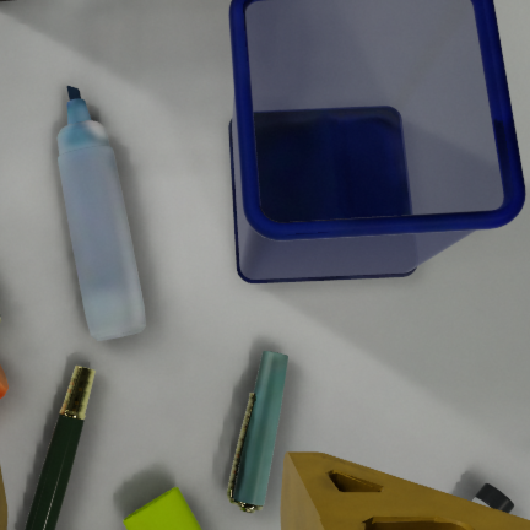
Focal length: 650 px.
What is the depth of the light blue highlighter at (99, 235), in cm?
29.4
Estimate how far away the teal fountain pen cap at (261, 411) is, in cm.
25.1
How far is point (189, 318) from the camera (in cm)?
28.2
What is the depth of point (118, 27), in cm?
31.2
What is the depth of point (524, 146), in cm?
29.8
